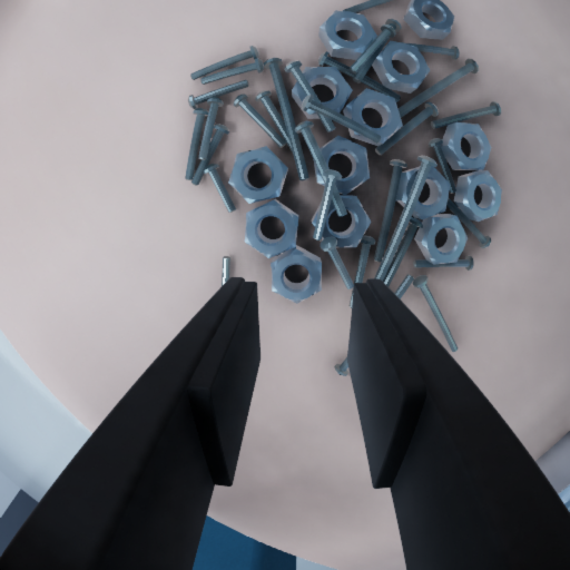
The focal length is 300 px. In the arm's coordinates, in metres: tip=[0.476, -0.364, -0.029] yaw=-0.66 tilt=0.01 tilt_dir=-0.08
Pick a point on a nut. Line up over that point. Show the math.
Nut: pixel (313, 281)
Spot straight below the gripper: (302, 274)
Gap right in the image ≈ 0.004 m
Gap up in the image ≈ 0.001 m
Image right, in the arm's axes = (cos(yaw), sin(yaw)) = (cos(-0.66), sin(-0.66)) = (0.790, -0.613)
Image up, in the arm's axes = (-sin(yaw), cos(yaw)) = (0.613, 0.790)
Move = gap right × image right + gap up × image up = 0.004 × (0.790, -0.613) + 0.001 × (0.613, 0.790) = (0.004, -0.002) m
Goal = tip + move = (0.476, -0.364) + (0.004, -0.002) = (0.480, -0.366) m
Distance to move = √(0.004² + (-0.002)²) = 0.004 m
Lined up to begin with (within 0.02 m)? 0.004 < 0.02, so yes
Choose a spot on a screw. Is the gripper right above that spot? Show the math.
Screw: pixel (273, 64)
Spot straight below the gripper: (302, 274)
Gap right in the image ≈ -0.010 m
Gap up in the image ≈ 0.080 m
Image right, in the arm's axes = (cos(yaw), sin(yaw)) = (cos(-0.66), sin(-0.66)) = (0.790, -0.613)
Image up, in the arm's axes = (-sin(yaw), cos(yaw)) = (0.613, 0.790)
Move = gap right × image right + gap up × image up = -0.010 × (0.790, -0.613) + 0.080 × (0.613, 0.790) = (0.041, 0.069) m
Goal = tip + move = (0.476, -0.364) + (0.041, 0.069) = (0.517, -0.295) m
Distance to move = √(0.041² + 0.069²) = 0.080 m
Lined up (within 0.02 m)? 0.080 ≥ 0.02, so no
